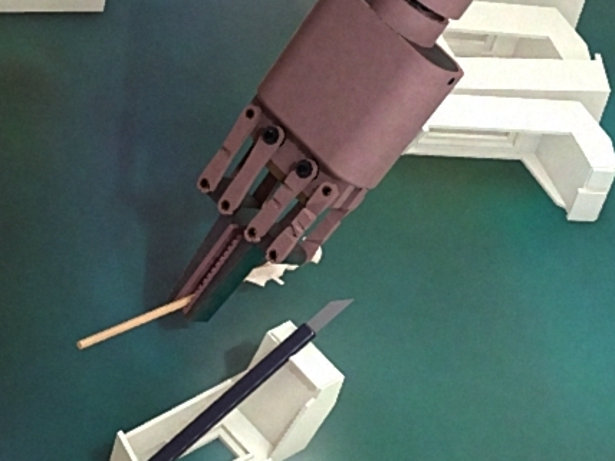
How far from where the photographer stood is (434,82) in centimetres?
163.0

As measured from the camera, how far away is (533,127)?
1843 mm

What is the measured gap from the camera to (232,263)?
1691mm

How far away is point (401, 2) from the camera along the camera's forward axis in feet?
5.352

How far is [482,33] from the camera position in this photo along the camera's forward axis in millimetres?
1888

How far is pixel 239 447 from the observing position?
1686 millimetres

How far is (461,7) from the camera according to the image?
1636 millimetres

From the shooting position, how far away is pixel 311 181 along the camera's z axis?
5.467 ft

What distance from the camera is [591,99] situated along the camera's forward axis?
1.875 m
